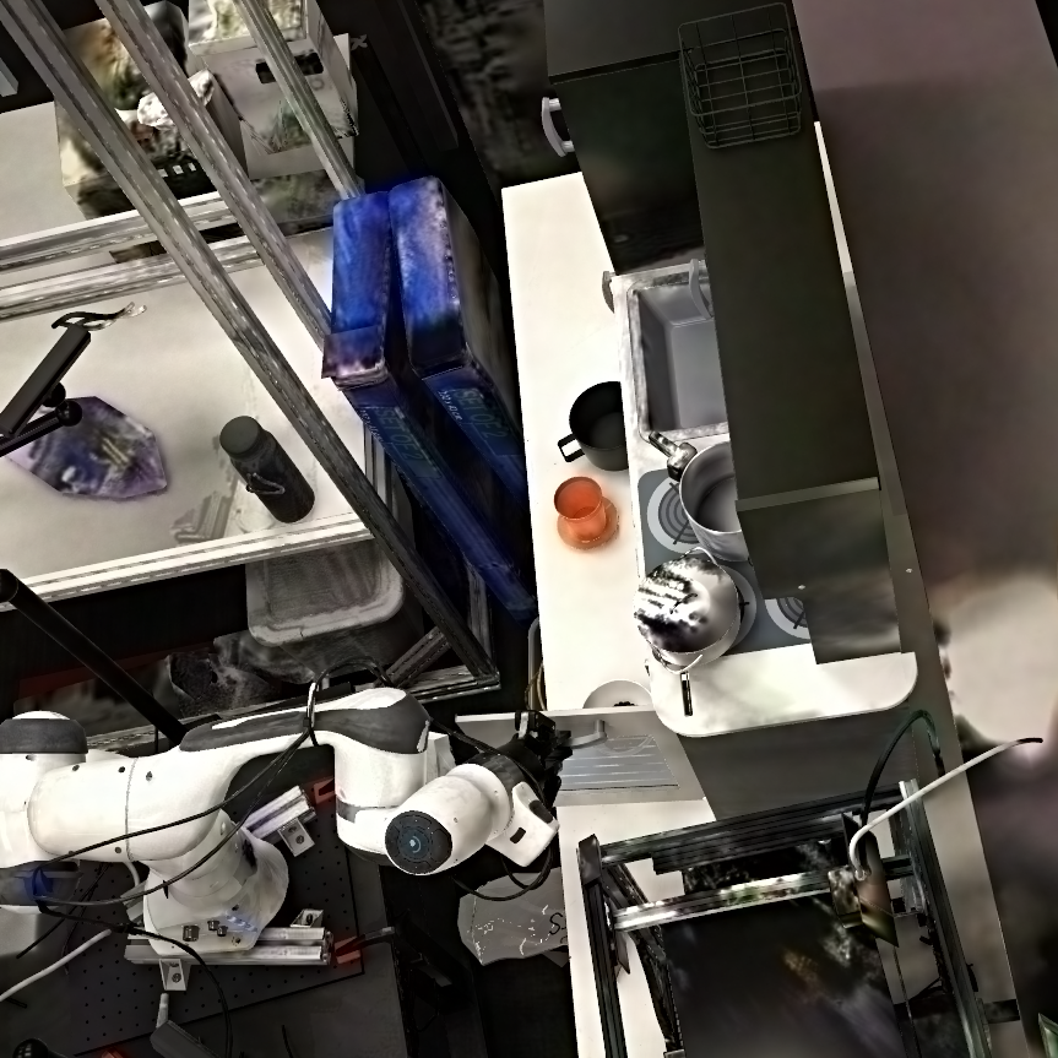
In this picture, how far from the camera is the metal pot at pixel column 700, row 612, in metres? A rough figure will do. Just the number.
1.9
